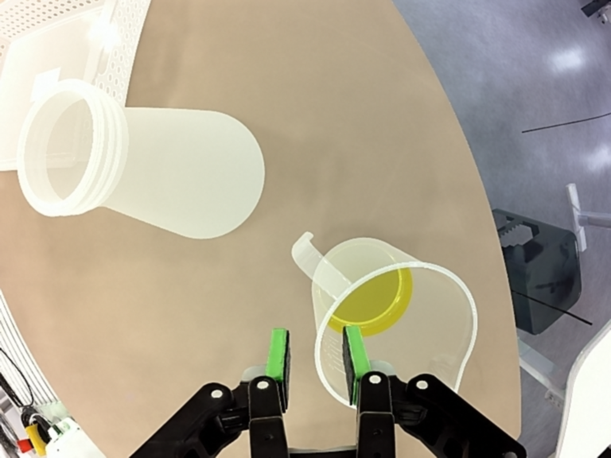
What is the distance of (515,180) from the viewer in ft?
3.71

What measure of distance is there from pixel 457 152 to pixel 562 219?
5.108ft

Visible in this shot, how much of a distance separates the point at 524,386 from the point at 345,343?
6.491 ft

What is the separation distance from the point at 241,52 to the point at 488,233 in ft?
0.94

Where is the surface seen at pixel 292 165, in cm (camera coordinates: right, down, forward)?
(-1.1, -5.2, 23.6)

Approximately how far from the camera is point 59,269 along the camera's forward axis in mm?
241

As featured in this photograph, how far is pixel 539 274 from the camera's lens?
0.70 metres

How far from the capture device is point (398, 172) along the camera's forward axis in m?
0.24

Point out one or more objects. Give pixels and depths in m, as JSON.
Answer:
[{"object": "translucent white conical flask", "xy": [126, 168], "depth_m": 0.086}, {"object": "stop switch", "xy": [36, 422], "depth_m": 0.406}]

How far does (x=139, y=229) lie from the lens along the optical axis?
0.24m

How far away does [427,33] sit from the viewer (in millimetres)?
1053

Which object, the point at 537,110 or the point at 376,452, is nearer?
the point at 376,452

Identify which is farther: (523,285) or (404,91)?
(523,285)

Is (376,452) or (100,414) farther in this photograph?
(100,414)

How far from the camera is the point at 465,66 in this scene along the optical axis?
1.07m

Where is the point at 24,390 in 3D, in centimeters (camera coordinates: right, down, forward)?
(-71.6, 41.2, 40.9)

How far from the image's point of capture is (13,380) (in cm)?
40.6

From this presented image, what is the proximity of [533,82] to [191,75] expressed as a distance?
1.69 meters
